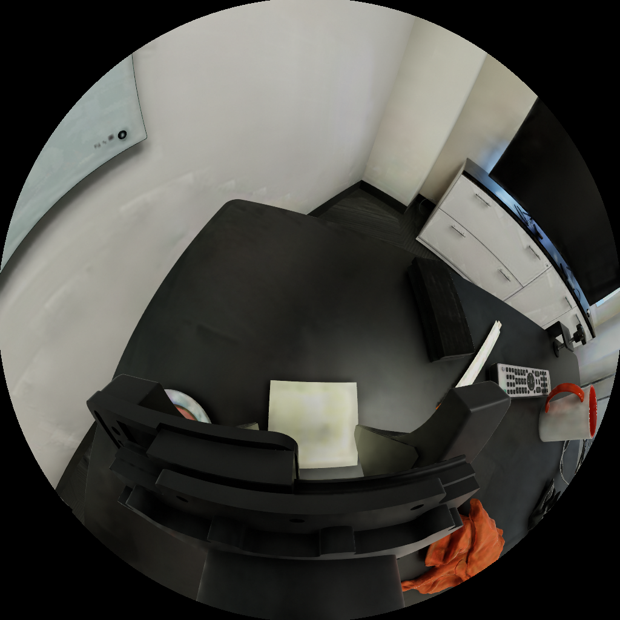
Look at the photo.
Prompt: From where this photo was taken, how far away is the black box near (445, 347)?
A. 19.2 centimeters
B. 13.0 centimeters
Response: A

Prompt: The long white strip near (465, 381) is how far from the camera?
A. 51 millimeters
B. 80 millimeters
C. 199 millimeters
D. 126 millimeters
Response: C

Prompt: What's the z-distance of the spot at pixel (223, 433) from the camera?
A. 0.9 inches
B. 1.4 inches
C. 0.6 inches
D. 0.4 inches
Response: B

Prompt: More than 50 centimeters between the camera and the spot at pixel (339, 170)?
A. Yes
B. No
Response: A

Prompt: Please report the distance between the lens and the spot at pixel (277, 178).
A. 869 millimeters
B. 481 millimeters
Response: A

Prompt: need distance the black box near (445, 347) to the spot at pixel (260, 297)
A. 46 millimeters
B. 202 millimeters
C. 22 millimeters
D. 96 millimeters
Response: B

